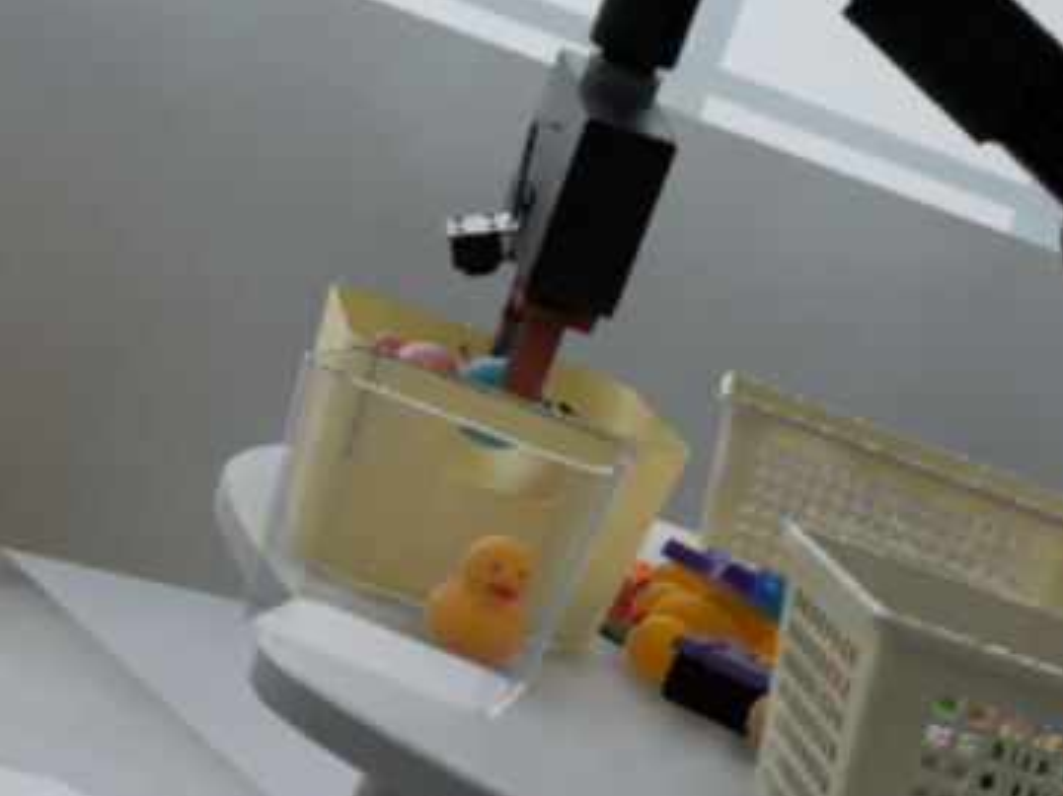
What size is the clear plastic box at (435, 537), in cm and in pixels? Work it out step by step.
Actual size ≈ 12.1 cm
Edges: (275, 473), (571, 592)
Size in pixels = sqrt((571 - 275)^2 + (592 - 473)^2) = 319 px
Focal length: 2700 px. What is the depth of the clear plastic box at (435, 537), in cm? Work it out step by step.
Distance from the camera = focal length * actual size / size in pixels = 2700 * 12.1 / 319 = 102.4 cm
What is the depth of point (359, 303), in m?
1.368
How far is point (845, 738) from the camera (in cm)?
91.7
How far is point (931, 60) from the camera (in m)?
1.242
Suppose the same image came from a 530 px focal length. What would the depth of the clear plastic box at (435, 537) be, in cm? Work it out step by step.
Distance from the camera = focal length * actual size / size in pixels = 530 * 12.1 / 319 = 20.1 cm
